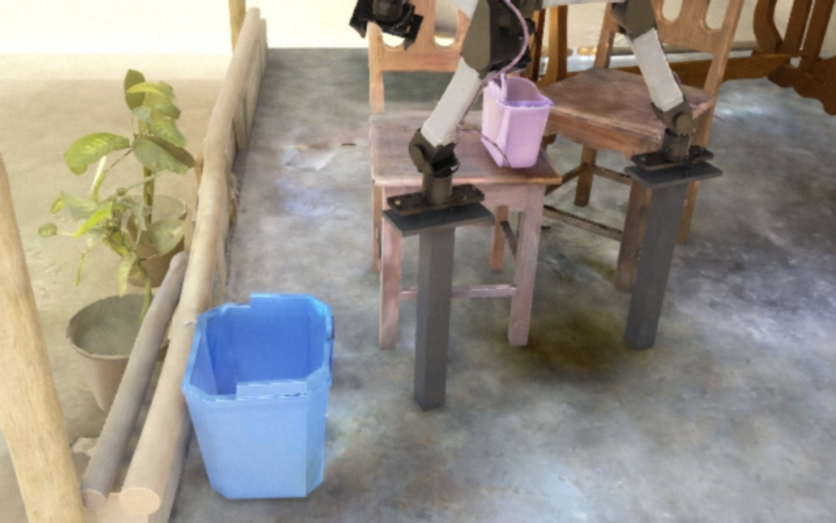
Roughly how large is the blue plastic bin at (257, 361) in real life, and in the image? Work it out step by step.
Physical size ≈ 42.7 cm
Opposite edges: (252, 498), (260, 292)
Size in the image = √((260 - 252)² + (498 - 292)²) = 206 px
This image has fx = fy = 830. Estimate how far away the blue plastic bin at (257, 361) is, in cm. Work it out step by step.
Depth = focal length · physical size / size in the image = 830 · 42.7 / 206 = 172.0 cm
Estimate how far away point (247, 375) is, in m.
1.897
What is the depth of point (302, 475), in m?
1.687
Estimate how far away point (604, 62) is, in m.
2.629
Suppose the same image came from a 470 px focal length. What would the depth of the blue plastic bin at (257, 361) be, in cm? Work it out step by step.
Depth = focal length · physical size / size in the image = 470 · 42.7 / 206 = 97.4 cm
